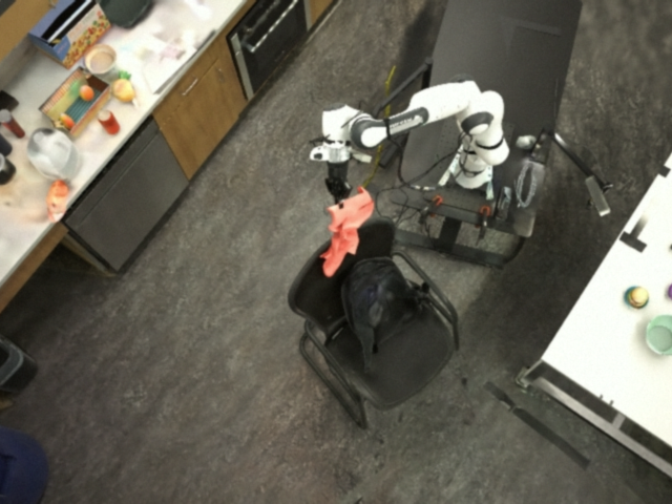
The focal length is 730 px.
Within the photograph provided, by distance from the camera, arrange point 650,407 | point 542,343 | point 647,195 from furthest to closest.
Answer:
point 542,343
point 647,195
point 650,407

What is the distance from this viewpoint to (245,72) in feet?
12.389

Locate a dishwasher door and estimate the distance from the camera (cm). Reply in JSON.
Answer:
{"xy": [139, 205], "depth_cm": 357.6}

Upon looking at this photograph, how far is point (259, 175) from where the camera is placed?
4.040 metres

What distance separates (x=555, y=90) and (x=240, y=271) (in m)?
1.804

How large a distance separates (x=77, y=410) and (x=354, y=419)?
1.391 metres

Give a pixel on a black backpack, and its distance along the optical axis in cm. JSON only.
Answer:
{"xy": [390, 300], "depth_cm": 305.9}

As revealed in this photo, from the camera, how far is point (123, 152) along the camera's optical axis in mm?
3201

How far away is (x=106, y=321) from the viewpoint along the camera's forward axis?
12.467ft

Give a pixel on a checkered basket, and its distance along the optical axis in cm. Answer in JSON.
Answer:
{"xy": [68, 97], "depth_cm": 318.5}

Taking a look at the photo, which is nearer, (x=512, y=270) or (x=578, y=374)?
(x=578, y=374)

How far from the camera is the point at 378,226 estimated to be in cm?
293.8

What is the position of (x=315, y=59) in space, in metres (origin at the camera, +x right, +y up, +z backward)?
(-0.120, 1.129, -4.272)

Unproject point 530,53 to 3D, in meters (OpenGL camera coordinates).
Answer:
(0.903, 0.923, -3.383)

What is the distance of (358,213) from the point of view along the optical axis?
259.7 cm

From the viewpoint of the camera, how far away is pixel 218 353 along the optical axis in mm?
3723

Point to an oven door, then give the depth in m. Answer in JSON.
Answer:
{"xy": [253, 69], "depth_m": 3.840}

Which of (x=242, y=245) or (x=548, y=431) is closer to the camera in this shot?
(x=548, y=431)

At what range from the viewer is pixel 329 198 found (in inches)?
156.65

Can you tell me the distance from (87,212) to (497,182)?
1.800 m

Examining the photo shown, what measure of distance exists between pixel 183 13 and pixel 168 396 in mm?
1854

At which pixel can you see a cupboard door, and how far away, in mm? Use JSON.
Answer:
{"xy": [213, 113], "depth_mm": 3752}
